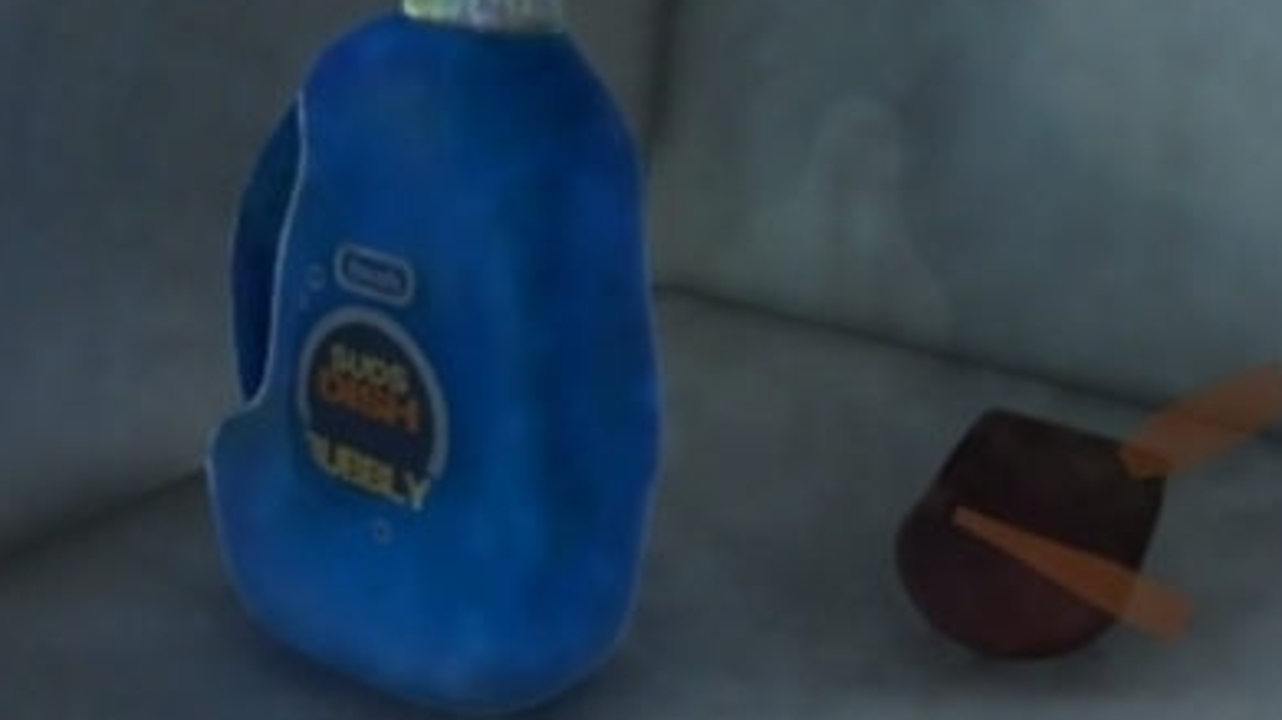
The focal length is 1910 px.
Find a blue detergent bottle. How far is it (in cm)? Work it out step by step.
Position in the image: (488, 412)
Edge pixels: (407, 696), (482, 33)
Size in pixels = sqrt((482 - 407)**2 + (696 - 33)**2) = 667 px
True size ~ 9.9 cm
Depth = focal length * true size / size in pixels = 1910 * 9.9 / 667 = 28.3 cm
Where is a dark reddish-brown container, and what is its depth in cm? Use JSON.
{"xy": [977, 570], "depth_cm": 30.8}
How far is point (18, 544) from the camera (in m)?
0.33
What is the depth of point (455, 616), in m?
0.28
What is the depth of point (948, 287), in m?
0.48
